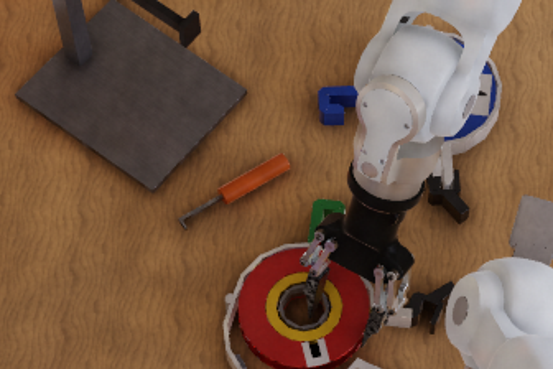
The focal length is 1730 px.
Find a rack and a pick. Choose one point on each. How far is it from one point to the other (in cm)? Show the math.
Rack: pixel (132, 76), depth ~ 176.8 cm
Pick: pixel (242, 180), depth ~ 172.0 cm
Gap in the image plane ~ 16.2 cm
Depth gap = 176.8 - 172.0 = 4.8 cm
Total distance = sqrt(gap in the image plane**2 + depth gap**2) = sqrt(16.2**2 + 4.8**2) = 16.9 cm
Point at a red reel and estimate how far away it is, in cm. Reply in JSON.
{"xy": [353, 298], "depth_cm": 166.9}
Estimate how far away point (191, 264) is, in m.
1.696
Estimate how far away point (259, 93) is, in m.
1.783
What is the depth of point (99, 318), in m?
1.665
